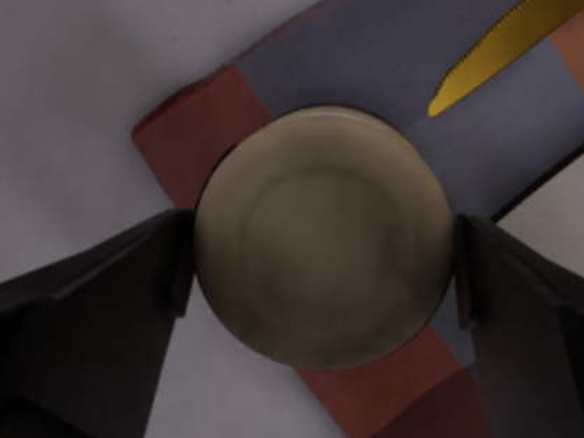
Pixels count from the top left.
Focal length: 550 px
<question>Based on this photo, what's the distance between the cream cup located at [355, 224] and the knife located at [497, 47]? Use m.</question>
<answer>~0.117 meters</answer>
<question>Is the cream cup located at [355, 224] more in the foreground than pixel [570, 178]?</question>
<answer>yep</answer>
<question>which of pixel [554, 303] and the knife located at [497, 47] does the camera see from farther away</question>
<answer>the knife located at [497, 47]</answer>
